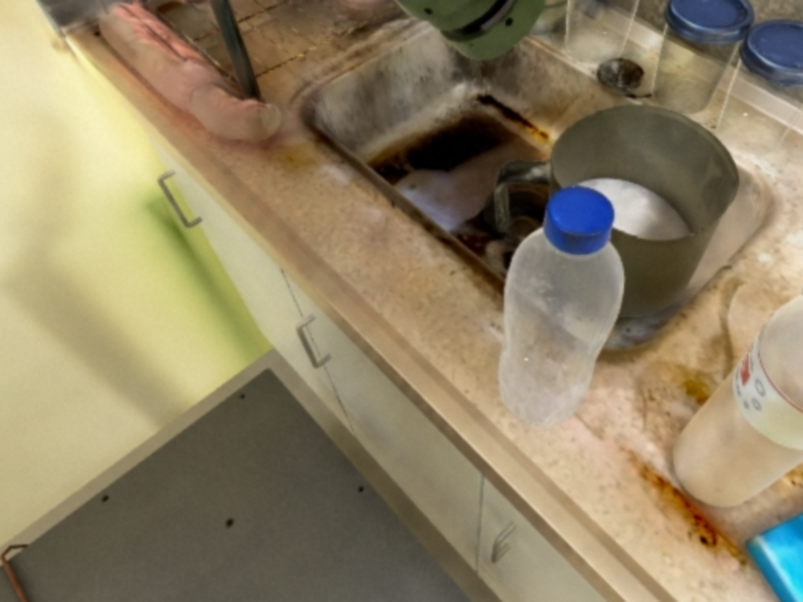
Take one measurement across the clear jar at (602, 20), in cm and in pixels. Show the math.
Actual size ≈ 7.3 cm
Endpoints: (568, 16), (631, 25)
Size in the image = √((631 - 568)² + (25 - 16)²) = 64 px
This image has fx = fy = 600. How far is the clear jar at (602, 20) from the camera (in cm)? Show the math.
Depth = focal length × actual size / size in the image = 600 × 7.3 / 64 = 68.4 cm
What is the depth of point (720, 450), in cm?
36.1
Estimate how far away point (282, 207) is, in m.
0.57
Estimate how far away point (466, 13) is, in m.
0.27
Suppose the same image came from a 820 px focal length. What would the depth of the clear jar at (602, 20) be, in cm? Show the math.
Depth = focal length × actual size / size in the image = 820 × 7.3 / 64 = 93.5 cm
